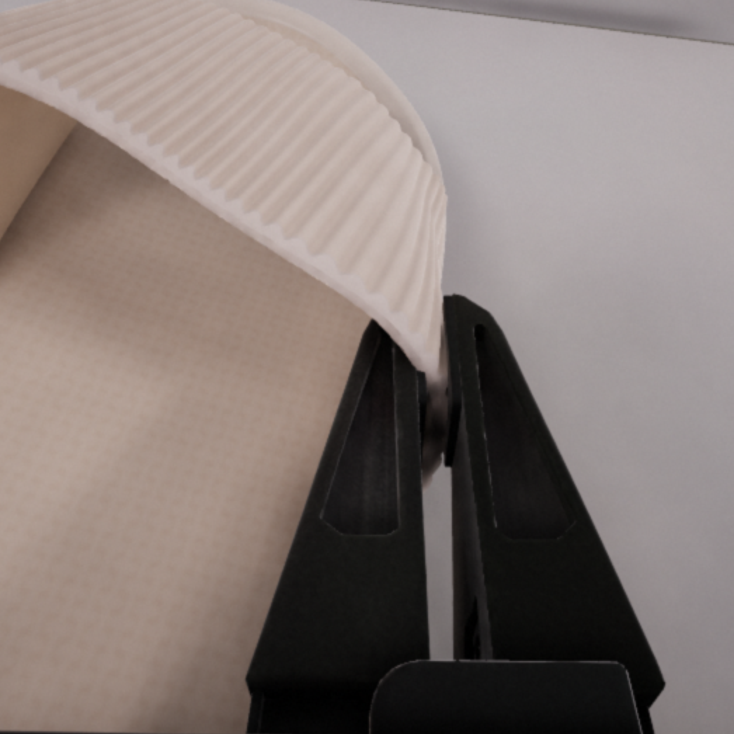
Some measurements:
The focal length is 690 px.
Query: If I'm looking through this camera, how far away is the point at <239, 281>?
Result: 147 mm.
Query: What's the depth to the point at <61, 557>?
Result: 107 mm.
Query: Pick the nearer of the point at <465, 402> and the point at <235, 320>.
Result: The point at <465, 402>.
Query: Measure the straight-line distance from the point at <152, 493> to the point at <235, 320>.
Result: 39 mm.
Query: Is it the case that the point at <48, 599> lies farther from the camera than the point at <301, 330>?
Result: No.
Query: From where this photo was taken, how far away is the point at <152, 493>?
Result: 116 mm.
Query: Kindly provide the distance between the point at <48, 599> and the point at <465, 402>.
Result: 68 mm.
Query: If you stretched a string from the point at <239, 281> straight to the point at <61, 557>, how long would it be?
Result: 65 mm.
